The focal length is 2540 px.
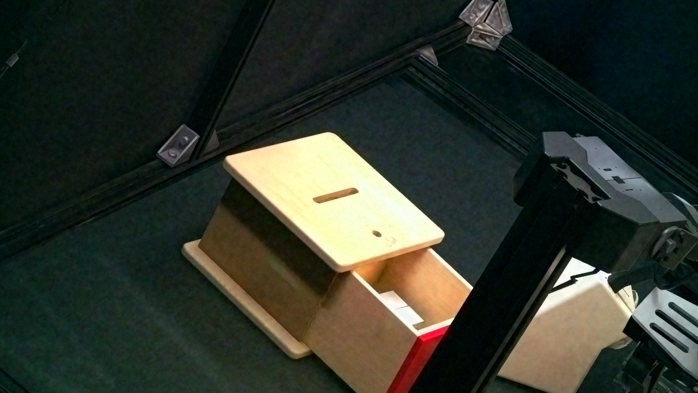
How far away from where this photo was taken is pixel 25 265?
6.923ft

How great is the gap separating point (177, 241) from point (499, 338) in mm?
635

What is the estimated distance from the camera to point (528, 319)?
1.656 metres

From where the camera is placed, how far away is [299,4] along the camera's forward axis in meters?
2.370

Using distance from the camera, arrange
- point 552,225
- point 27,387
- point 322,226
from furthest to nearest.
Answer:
point 322,226
point 27,387
point 552,225

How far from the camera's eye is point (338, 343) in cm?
214.9

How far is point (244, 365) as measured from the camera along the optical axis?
2129 millimetres

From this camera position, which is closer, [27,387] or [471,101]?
[27,387]

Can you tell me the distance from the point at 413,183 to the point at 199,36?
366mm

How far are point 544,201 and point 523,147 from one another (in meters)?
1.011

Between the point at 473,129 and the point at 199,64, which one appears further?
the point at 473,129

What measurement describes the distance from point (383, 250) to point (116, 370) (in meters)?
0.260

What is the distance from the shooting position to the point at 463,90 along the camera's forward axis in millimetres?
2669

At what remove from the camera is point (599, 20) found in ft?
9.118

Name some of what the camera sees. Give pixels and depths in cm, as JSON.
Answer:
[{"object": "wooden toy coin box", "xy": [296, 218], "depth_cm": 213.7}]

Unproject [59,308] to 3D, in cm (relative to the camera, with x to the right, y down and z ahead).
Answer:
(-23.7, 9.1, 208.2)

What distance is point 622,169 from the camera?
5.477 ft

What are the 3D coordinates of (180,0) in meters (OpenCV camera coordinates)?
(-0.141, -0.164, 2.129)
